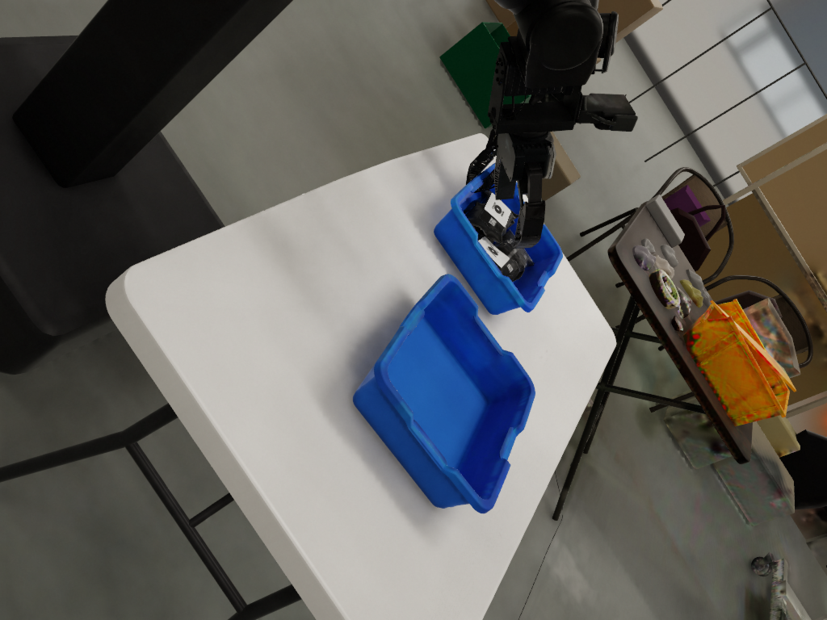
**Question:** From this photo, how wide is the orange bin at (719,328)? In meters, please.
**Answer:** 0.21

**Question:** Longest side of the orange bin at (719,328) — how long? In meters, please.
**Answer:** 0.36

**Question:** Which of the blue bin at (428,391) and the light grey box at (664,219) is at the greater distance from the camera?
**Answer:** light grey box

